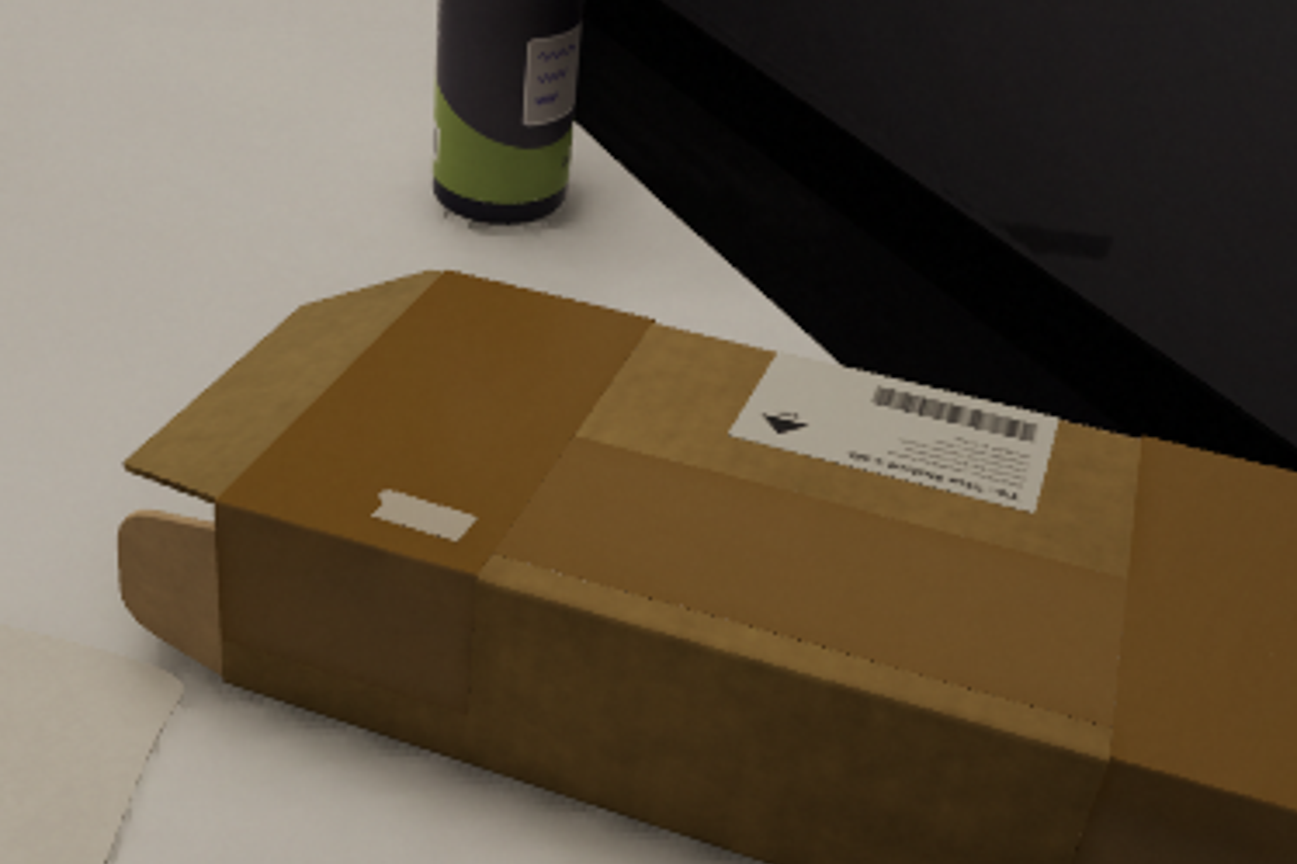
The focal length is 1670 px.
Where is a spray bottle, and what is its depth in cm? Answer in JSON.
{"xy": [490, 130], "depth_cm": 56.8}
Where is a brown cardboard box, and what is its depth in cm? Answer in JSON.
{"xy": [1225, 661], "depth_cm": 34.4}
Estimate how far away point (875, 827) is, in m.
0.346
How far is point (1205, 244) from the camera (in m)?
1.642
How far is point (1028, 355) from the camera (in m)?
1.885
